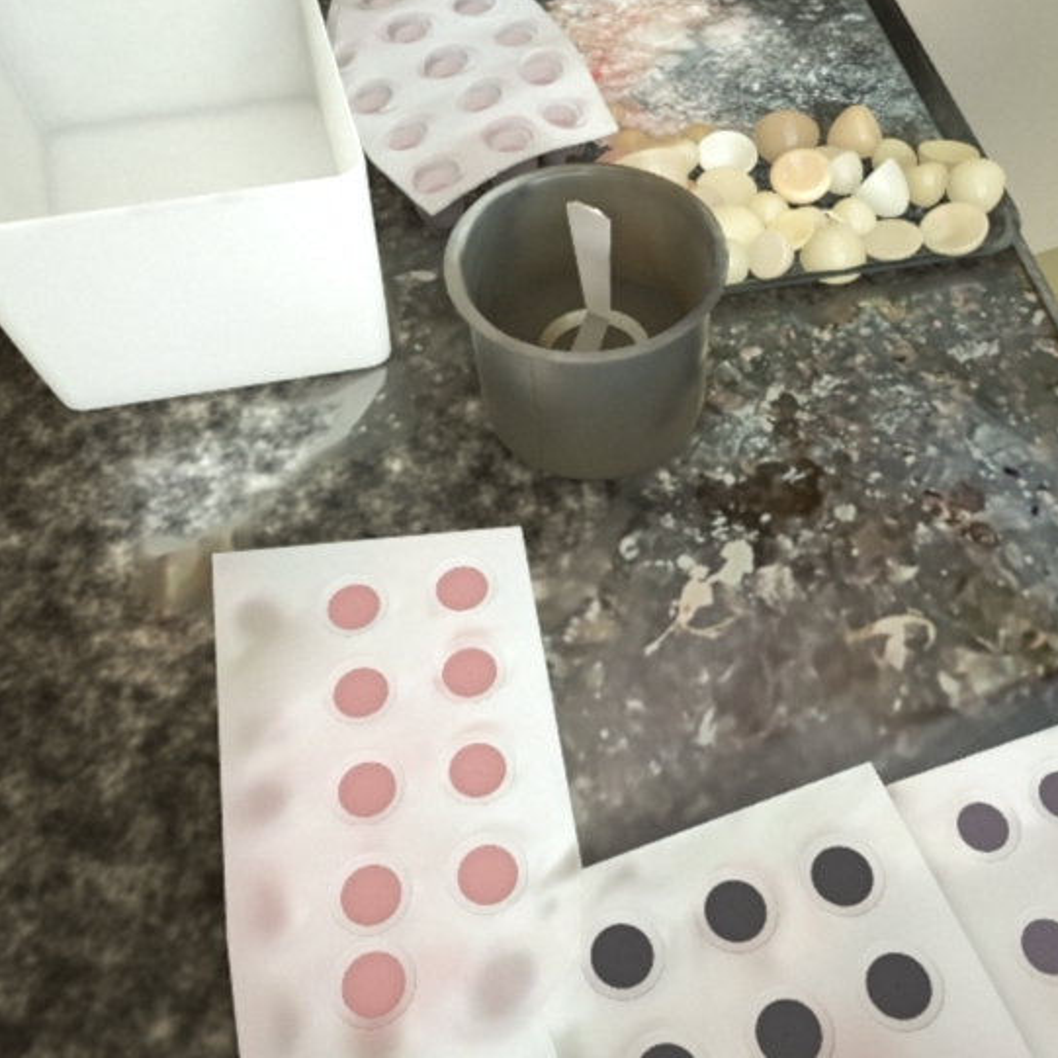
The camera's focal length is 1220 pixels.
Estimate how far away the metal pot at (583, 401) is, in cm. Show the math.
Physical size ≈ 20.2 cm
Edges: (556, 166), (650, 466)
Size in the image = √((650 − 556)² + (466 − 166)²) = 314 px
Distance from the camera = focal length × physical size / size in the image = 1220 × 20.2 / 314 = 78.5 cm
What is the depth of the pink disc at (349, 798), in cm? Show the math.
Physical size ≈ 18.0 cm
Edges: (223, 804), (566, 790)
Size in the image = √((566 − 223)² + (804 − 790)²) = 343 px
Distance from the camera = focal length × physical size / size in the image = 1220 × 18.0 / 343 = 64.0 cm
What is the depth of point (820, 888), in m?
0.604
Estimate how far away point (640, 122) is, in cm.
99.7
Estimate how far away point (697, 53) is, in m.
1.055
